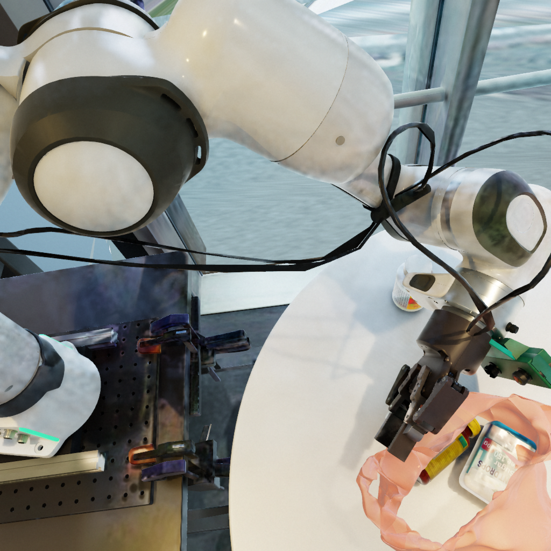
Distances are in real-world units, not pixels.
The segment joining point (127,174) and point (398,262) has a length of 59.4 centimetres.
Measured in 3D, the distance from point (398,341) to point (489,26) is 76.7 centimetres.
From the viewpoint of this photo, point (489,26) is 98.1 centimetres away.
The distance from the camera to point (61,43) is 28.5 centimetres.
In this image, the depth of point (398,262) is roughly 77.2 centimetres.
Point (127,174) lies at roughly 26.2 centimetres from the camera.
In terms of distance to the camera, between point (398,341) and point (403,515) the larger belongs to point (398,341).
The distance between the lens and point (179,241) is 184.2 centimetres.
